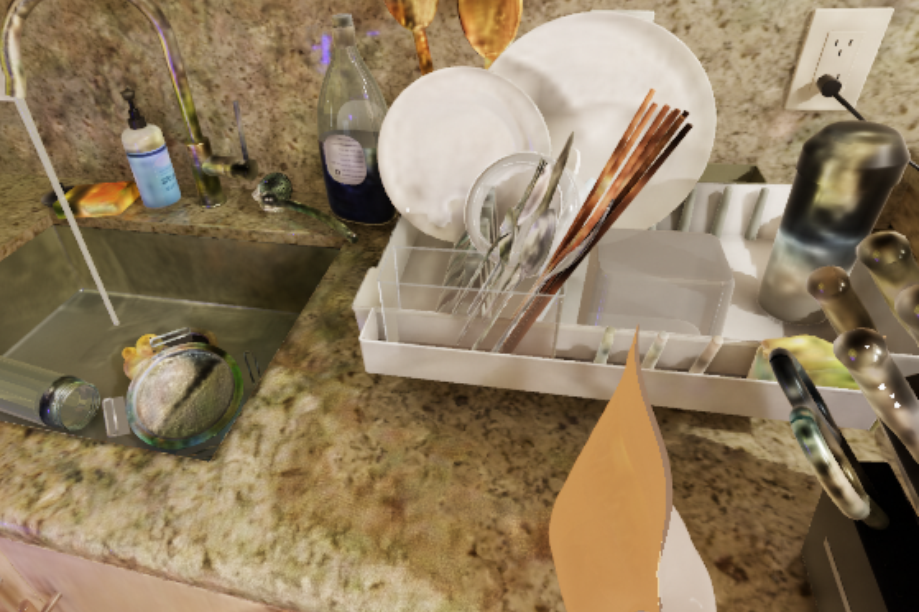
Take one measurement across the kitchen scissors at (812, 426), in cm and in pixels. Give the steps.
Real span ≈ 11.0 cm
Endpoints: (769, 352), (871, 527)
Apparent span = √((871 − 769)² + (527 − 352)²) = 203 px
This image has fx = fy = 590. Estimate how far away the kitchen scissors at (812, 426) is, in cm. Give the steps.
Distance = focal length × real span ÷ apparent span = 590 × 11.0 ÷ 203 = 32.0 cm
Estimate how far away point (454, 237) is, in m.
0.713
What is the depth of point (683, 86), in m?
0.619
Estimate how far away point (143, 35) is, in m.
0.884
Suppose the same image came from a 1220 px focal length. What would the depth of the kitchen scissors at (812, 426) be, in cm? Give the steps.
Distance = focal length × real span ÷ apparent span = 1220 × 11.0 ÷ 203 = 66.1 cm
